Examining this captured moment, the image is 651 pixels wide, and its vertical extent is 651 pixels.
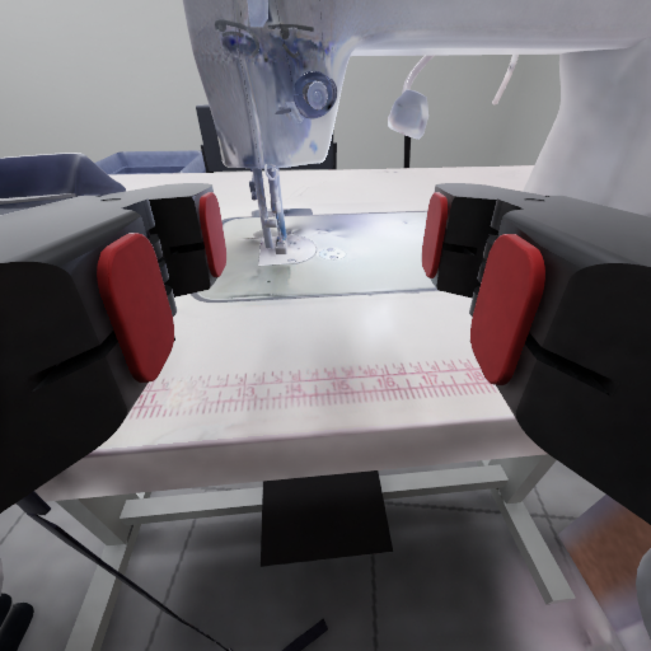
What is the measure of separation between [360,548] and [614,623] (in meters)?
0.532

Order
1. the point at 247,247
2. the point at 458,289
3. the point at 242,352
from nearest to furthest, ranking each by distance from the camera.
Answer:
the point at 458,289 → the point at 242,352 → the point at 247,247

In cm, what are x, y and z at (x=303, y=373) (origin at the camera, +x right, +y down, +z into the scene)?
(-1.3, 2.7, 18.1)

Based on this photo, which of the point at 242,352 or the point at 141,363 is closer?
the point at 141,363

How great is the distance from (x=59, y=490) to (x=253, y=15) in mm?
254

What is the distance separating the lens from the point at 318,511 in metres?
0.723

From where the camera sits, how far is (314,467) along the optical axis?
0.168 meters

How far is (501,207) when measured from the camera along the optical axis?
3.90 inches

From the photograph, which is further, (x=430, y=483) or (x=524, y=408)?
(x=430, y=483)

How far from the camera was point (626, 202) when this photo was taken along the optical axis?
0.858 ft

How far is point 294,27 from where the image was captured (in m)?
0.185

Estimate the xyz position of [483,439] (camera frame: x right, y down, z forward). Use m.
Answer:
(0.083, 0.060, 0.167)

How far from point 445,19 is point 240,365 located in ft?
0.776

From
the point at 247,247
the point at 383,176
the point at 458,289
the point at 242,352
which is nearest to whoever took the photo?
the point at 458,289

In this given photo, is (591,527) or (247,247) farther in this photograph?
(591,527)

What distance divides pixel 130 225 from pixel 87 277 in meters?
0.024

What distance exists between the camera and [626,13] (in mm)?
192

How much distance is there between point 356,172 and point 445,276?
0.494 m

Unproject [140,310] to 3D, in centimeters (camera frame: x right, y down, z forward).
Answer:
(-4.4, -0.3, 7.5)

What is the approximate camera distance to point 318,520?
0.712m

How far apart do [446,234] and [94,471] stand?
0.624 feet

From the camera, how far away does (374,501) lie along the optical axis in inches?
29.08

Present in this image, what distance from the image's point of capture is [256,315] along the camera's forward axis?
0.735 feet
